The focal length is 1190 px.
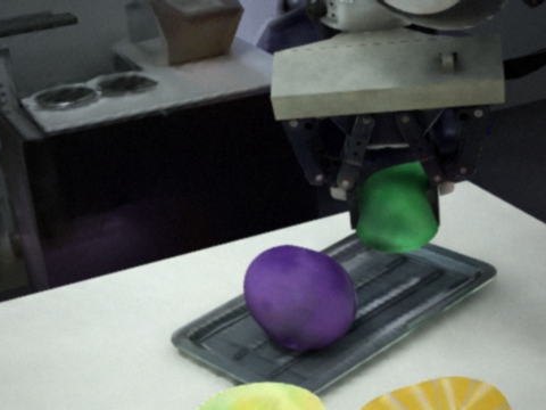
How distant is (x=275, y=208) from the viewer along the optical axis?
272.8 centimetres

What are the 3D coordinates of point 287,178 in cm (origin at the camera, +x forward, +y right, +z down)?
(271.5, 3.3, -6.1)

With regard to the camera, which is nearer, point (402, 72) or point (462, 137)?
point (402, 72)

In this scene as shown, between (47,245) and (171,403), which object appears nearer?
(171,403)

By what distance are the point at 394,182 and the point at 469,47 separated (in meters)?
0.167

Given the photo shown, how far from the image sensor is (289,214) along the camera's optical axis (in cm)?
274.8

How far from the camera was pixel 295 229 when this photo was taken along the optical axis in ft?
3.474

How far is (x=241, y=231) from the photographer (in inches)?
106.65

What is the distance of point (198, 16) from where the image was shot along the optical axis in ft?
8.547

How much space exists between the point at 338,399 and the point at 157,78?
1.983m

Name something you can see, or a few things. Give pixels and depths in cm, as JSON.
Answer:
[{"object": "green toy produce", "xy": [396, 195], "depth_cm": 82.3}, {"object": "purple rounded toy", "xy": [313, 300], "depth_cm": 81.2}]

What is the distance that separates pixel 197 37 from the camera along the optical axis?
8.743ft

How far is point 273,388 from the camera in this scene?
739mm

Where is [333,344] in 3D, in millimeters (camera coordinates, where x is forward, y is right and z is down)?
(854, 44, 100)

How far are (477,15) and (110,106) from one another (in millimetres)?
2032

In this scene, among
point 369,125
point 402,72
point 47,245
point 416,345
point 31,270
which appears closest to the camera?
point 402,72

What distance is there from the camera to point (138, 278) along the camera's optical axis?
3.263 ft

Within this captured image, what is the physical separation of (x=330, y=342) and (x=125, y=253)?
5.931ft
